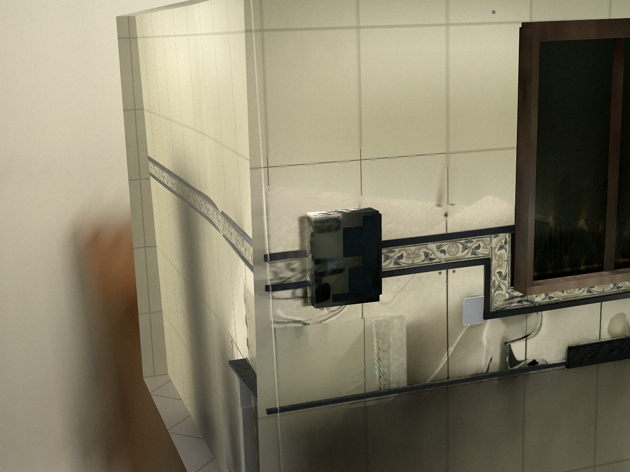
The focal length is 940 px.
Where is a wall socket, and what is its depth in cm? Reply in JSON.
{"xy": [473, 310], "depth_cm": 361.2}
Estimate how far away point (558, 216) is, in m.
3.612
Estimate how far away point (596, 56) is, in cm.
353.3
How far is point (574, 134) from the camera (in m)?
3.567
